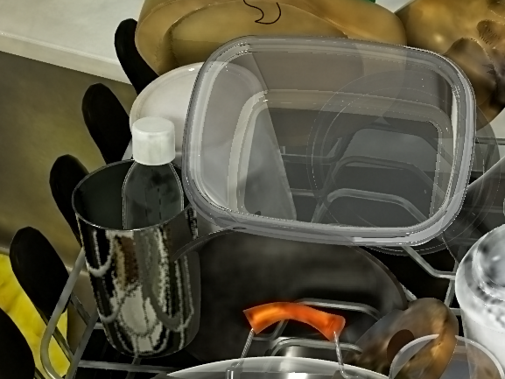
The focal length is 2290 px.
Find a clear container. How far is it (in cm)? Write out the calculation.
Location: (391, 168)
Opposite edges: (184, 124), (473, 156)
Span in pixels = sqrt((473 - 184)^2 + (156 - 124)^2) = 291 px
Physical span: about 15.7 cm
Depth = focal length * physical span / span in pixels = 2290 * 15.7 / 291 = 123.5 cm
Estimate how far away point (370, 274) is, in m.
1.283
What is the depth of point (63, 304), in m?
1.263
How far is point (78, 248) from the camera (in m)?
1.783
